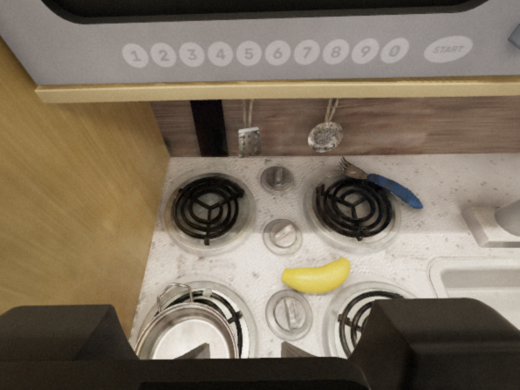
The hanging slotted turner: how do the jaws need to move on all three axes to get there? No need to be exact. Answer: 2 cm to the right, 5 cm up and 26 cm forward from the fingertips.
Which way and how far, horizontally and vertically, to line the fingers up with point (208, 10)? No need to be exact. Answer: 2 cm to the left and 17 cm up in the tool frame.
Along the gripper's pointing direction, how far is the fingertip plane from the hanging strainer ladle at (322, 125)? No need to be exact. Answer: Around 25 cm to go.
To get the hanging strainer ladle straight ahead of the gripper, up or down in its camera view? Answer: Up in the wrist-cam view.
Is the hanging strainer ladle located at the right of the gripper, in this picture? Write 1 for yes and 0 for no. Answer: 1
